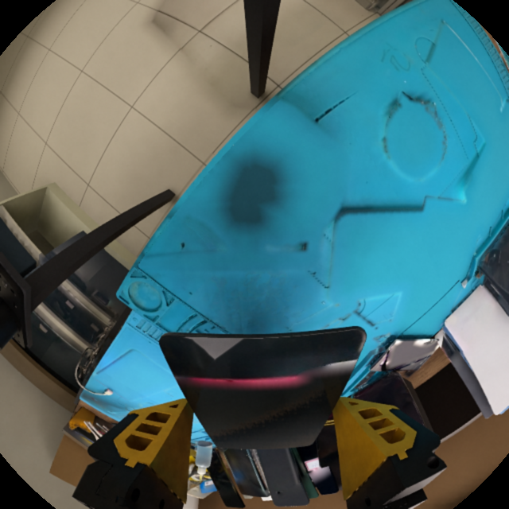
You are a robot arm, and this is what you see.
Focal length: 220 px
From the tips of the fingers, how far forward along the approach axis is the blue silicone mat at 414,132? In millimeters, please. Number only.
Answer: 40
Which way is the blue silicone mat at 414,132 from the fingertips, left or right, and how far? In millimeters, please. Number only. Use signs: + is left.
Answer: -109
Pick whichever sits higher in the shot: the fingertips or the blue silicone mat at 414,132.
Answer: the blue silicone mat at 414,132
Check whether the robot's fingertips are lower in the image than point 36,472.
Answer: no
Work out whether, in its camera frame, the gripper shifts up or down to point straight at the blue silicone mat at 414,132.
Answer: up
